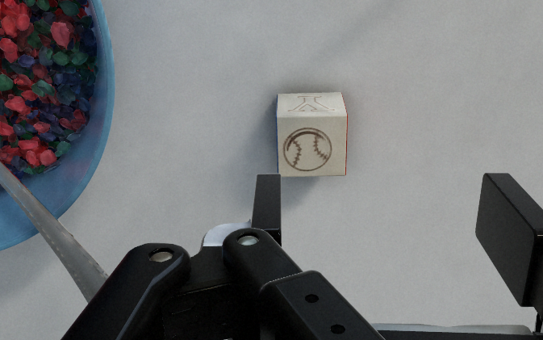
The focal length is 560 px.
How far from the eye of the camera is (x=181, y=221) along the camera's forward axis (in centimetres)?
29.9

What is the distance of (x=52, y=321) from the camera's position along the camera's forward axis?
13.10 inches

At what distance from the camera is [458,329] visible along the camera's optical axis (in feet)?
0.326

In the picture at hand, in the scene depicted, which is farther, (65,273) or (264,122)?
(65,273)

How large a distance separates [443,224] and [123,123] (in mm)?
173

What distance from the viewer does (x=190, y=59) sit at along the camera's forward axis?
26.0cm

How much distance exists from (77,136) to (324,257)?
0.482 feet

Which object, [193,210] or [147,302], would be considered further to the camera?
[193,210]

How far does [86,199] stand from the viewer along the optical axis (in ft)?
0.967

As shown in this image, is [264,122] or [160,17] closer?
[160,17]

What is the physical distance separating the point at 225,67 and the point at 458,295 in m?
0.184

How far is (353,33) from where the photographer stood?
252 millimetres

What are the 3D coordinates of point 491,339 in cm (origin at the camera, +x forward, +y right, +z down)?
(9.6, 3.8, 2.9)

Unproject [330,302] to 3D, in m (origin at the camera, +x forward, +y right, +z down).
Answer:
(0.095, 0.010, 0.023)

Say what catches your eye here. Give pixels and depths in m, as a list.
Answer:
- letter block (323, 119): 0.239 m
- spoon (92, 270): 0.195 m

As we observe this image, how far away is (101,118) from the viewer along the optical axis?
0.210 metres

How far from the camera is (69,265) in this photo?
0.201 meters

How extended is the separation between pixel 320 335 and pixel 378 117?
195 millimetres
